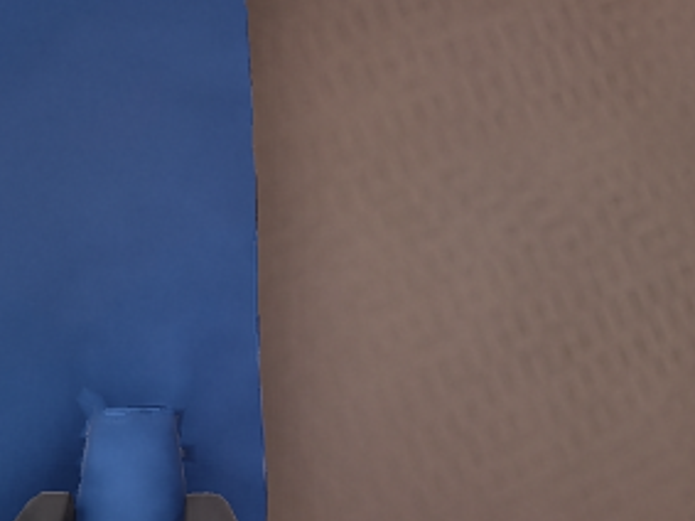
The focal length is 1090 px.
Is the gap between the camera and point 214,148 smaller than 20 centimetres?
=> Yes
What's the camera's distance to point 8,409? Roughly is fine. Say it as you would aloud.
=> Nine centimetres
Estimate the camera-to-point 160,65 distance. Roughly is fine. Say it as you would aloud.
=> Ten centimetres
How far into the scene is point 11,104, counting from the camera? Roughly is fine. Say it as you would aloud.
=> Nine centimetres
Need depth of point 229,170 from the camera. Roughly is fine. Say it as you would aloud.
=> Ten centimetres
